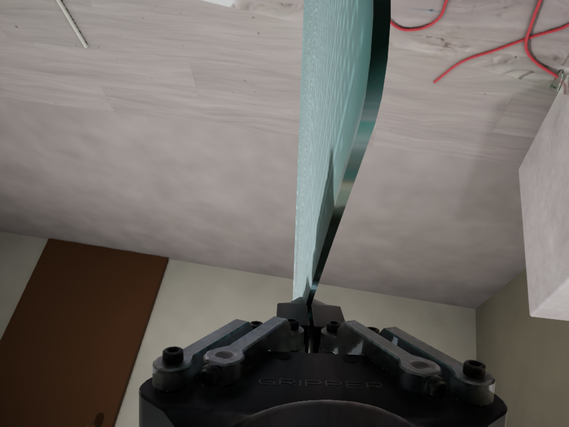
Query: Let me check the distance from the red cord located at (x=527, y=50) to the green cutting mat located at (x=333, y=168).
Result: approx 1198 mm
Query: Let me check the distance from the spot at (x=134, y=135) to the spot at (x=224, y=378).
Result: approx 1731 mm
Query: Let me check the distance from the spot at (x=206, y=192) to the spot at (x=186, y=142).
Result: approx 352 mm
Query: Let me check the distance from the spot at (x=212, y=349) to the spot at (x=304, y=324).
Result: approx 51 mm
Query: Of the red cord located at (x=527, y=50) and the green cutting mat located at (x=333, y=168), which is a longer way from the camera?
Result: The red cord, by depth.
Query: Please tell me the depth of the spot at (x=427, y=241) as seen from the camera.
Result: Depth: 2033 mm.
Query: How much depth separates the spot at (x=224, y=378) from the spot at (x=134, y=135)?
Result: by 1604 mm
